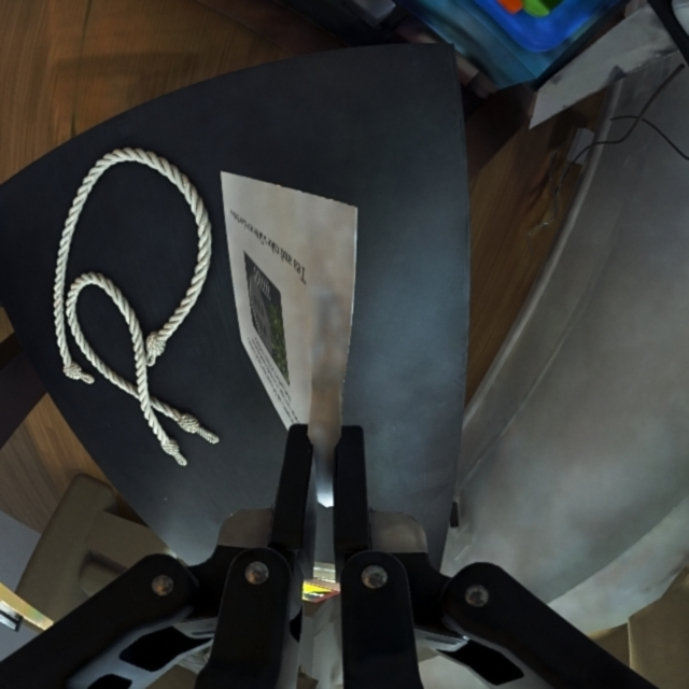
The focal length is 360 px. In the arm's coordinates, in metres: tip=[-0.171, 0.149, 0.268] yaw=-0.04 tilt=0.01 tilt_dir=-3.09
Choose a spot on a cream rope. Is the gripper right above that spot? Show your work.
Cream rope: pixel (183, 183)
Where the gripper would land: (341, 241)
Error right in the image ≈ -0.127 m
Error up in the image ≈ 0.057 m
Image right, in the arm's axes = (cos(yaw), sin(yaw)) = (cos(-0.04), sin(-0.04)) = (0.999, -0.040)
Image up, in the arm's axes = (-sin(yaw), cos(yaw)) = (0.040, 0.999)
Move = error right × image right + error up × image up = -0.127 × (0.999, -0.040) + 0.057 × (0.040, 0.999) = (-0.125, 0.062) m
Goal = tip + move = (-0.171, 0.149) + (-0.125, 0.062) = (-0.296, 0.211) m
Distance to move = √((-0.125)² + 0.062²) = 0.140 m
Lined up (within 0.02 m)? 0.140 ≥ 0.02, so no
